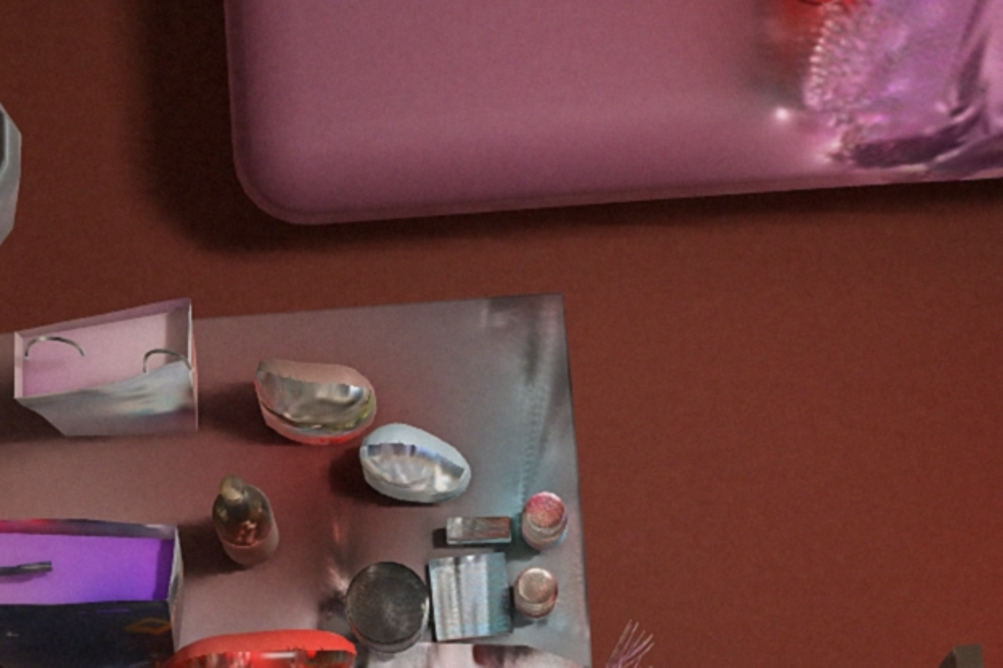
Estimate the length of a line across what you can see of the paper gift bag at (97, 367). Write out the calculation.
Physical size: about 23.2 cm
Edge pixels: (14, 370), (196, 365)
Apparent size = sqrt((196 - 14)^2 + (370 - 365)^2) = 182 px
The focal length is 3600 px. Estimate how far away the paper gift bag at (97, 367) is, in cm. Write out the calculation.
Depth = focal length * physical size / apparent size = 3600 * 23.2 / 182 = 458.9 cm
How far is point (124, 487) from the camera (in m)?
4.661
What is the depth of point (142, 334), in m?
4.430
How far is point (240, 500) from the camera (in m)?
4.344
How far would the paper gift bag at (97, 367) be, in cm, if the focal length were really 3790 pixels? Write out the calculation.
Depth = focal length * physical size / apparent size = 3790 * 23.2 / 182 = 483.1 cm
